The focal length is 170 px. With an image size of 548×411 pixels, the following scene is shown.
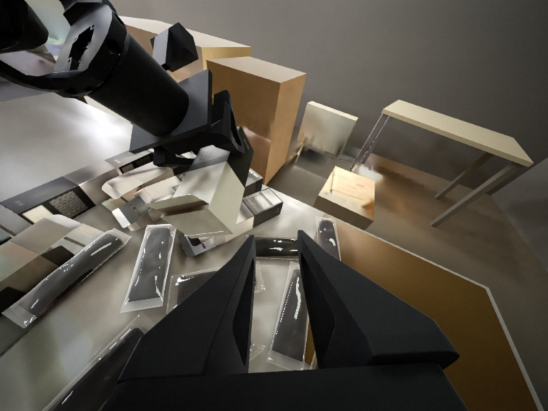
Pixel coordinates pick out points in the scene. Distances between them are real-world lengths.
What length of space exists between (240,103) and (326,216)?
3.656 ft

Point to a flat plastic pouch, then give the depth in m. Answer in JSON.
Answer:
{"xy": [107, 247], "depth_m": 0.320}

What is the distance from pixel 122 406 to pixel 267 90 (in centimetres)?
130.8

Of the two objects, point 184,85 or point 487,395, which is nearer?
point 184,85

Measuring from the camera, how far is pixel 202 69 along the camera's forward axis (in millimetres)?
1258

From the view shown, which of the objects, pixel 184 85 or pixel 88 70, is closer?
pixel 88 70

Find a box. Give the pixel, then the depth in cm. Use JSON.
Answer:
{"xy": [70, 194], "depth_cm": 34.9}

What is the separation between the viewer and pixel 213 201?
177 millimetres

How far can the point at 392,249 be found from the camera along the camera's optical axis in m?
0.456

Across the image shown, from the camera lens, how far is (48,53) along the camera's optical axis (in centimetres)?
77.6

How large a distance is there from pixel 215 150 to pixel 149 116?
0.325 ft

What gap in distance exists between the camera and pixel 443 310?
36.7 centimetres

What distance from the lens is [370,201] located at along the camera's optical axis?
3.074 ft

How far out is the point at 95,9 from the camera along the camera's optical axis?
0.120 meters

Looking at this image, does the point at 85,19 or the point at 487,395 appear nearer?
the point at 85,19

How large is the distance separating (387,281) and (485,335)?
195 millimetres

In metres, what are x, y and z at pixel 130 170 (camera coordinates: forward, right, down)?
(0.435, -0.363, -0.087)

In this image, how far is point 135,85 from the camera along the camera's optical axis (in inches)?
5.07

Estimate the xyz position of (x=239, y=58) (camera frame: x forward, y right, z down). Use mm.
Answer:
(1346, -271, -1146)
